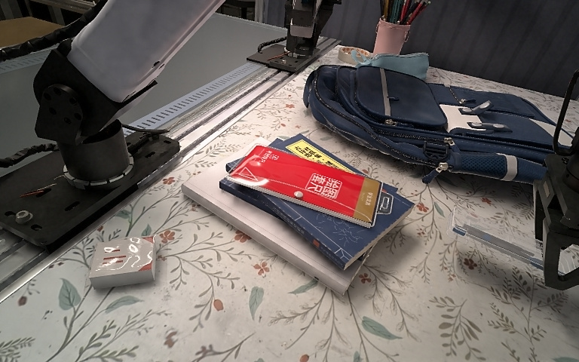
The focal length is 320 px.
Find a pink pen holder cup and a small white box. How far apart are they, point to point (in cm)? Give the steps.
Pink pen holder cup: at (395, 38), depth ≈ 83.5 cm
Small white box: at (121, 256), depth ≈ 27.6 cm
Gap across the image ≈ 61.7 cm
Depth gap = 83.5 - 27.6 = 55.9 cm
Total distance = √(gap across the image² + depth gap²) = √(61.7² + 55.9²) = 83.3 cm
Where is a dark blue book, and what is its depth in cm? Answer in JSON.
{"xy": [329, 240], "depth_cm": 29.9}
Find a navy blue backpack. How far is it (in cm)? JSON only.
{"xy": [402, 102], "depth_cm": 54.3}
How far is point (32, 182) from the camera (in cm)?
35.5
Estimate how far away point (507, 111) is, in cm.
58.1
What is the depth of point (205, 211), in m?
0.361
